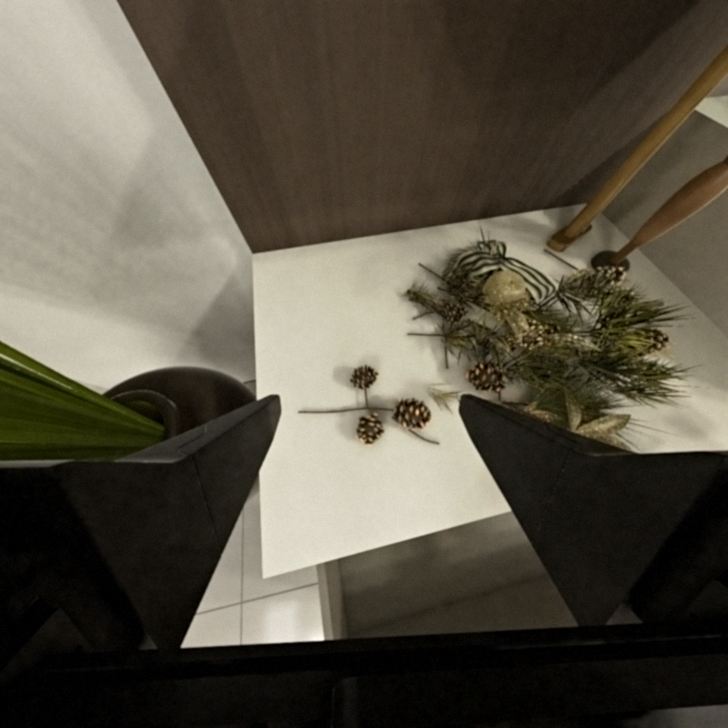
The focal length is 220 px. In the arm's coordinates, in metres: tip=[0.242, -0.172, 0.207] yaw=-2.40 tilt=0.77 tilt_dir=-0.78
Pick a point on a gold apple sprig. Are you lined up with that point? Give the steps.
Gold apple sprig: at (501, 298)
Going straight down, the gripper lands at: (367, 441)
Gap right in the picture ~ 0.219 m
Gap up in the picture ~ 0.213 m
Picture right, in the arm's axes = (cos(yaw), sin(yaw)) = (cos(-2.40), sin(-2.40)) = (-0.737, -0.675)
Picture up, in the arm's axes = (-sin(yaw), cos(yaw)) = (0.675, -0.737)
Move = gap right * picture right + gap up * picture up = 0.219 * (-0.737, -0.675) + 0.213 * (0.675, -0.737) = (-0.018, -0.305) m
New position = tip + move = (0.242, -0.172) + (-0.018, -0.305) = (0.224, -0.477) m
Distance to move = sqrt((-0.018)**2 + (-0.305)**2) = 0.306 m
Lined up (within 0.02 m)? 0.306 >= 0.02, so no
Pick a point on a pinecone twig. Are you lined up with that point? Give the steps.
Pinecone twig: at (410, 414)
Going straight down, the gripper lands at: (367, 441)
Gap right in the picture ~ 0.060 m
Gap up in the picture ~ 0.034 m
Picture right, in the arm's axes = (cos(yaw), sin(yaw)) = (cos(-2.40), sin(-2.40)) = (-0.737, -0.675)
Picture up, in the arm's axes = (-sin(yaw), cos(yaw)) = (0.675, -0.737)
Move = gap right * picture right + gap up * picture up = 0.060 * (-0.737, -0.675) + 0.034 * (0.675, -0.737) = (-0.021, -0.066) m
New position = tip + move = (0.242, -0.172) + (-0.021, -0.066) = (0.221, -0.238) m
Distance to move = sqrt((-0.021)**2 + (-0.066)**2) = 0.069 m
Lined up (within 0.02 m)? 0.069 >= 0.02, so no
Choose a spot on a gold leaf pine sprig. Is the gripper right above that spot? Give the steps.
Gold leaf pine sprig: at (582, 416)
Going straight down, the gripper lands at: (367, 441)
Gap right in the picture ~ 0.287 m
Gap up in the picture ~ 0.027 m
Picture right, in the arm's axes = (cos(yaw), sin(yaw)) = (cos(-2.40), sin(-2.40)) = (-0.737, -0.675)
Picture up, in the arm's axes = (-sin(yaw), cos(yaw)) = (0.675, -0.737)
Move = gap right * picture right + gap up * picture up = 0.287 * (-0.737, -0.675) + 0.027 * (0.675, -0.737) = (-0.193, -0.214) m
New position = tip + move = (0.242, -0.172) + (-0.193, -0.214) = (0.049, -0.386) m
Distance to move = sqrt((-0.193)**2 + (-0.214)**2) = 0.288 m
Lined up (within 0.02 m)? 0.288 >= 0.02, so no
